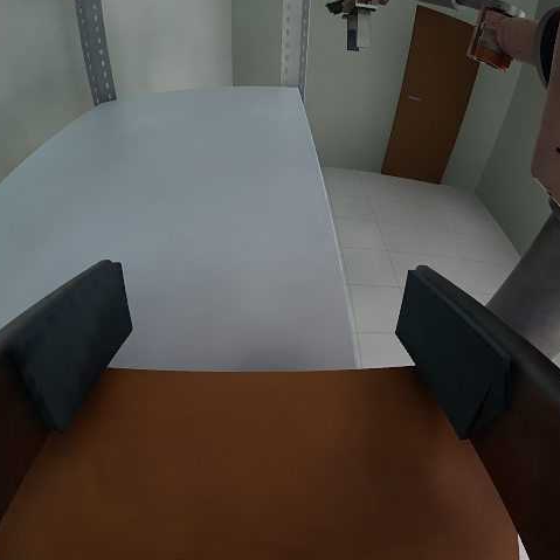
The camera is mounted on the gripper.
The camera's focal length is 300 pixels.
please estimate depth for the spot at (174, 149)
About 11.0 in.
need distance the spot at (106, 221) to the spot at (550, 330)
Close to 20.4 in.
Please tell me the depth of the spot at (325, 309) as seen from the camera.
Somewhere near 6.1 in.
